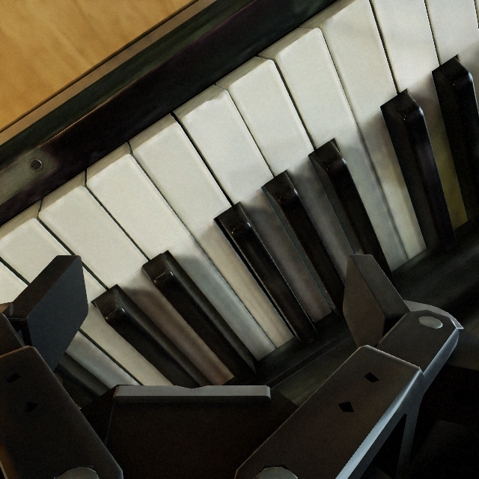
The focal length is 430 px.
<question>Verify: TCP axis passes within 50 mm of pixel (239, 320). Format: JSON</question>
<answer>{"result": false}</answer>
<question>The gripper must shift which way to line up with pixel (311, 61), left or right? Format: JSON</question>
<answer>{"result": "right"}</answer>
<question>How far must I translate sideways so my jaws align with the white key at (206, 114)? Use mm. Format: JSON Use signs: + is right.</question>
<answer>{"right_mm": -6}</answer>
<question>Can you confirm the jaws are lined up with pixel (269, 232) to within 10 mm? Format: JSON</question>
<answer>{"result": false}</answer>
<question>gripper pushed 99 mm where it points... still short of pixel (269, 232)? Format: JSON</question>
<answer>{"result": false}</answer>
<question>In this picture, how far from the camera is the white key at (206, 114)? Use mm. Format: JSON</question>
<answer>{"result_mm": 181}</answer>
